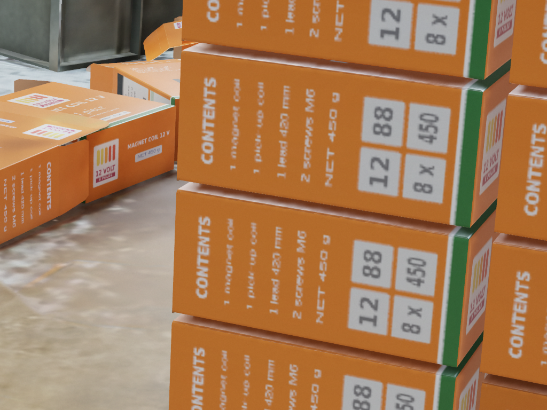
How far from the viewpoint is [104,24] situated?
1.401 meters

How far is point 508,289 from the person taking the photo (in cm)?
51.0

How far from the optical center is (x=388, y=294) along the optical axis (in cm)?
52.6

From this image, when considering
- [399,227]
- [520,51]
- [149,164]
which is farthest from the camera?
[149,164]

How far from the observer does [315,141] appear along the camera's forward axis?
521mm

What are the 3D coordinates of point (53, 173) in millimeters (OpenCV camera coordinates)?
(-136, -19, 954)

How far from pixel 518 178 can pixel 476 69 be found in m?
0.038

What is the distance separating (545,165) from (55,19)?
0.911 m

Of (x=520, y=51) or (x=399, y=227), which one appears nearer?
(x=520, y=51)

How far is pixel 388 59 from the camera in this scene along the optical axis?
1.654ft

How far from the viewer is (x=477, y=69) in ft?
1.621

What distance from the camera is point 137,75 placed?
1.156 m

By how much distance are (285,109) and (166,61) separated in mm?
719

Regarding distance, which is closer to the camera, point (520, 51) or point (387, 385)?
point (520, 51)

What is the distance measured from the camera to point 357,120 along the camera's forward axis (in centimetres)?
51.4

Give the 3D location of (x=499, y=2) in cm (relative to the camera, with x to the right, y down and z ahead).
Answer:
(7.2, -6.5, 49.6)

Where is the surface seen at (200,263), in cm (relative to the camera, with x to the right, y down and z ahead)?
(-2.6, 2.1, 55.0)

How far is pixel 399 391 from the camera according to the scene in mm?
535

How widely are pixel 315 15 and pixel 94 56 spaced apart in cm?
91.4

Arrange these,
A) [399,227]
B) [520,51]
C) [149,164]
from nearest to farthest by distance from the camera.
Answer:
1. [520,51]
2. [399,227]
3. [149,164]

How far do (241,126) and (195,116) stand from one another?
0.68 inches

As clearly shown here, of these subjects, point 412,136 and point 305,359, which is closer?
point 412,136

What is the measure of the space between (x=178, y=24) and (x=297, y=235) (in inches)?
34.57
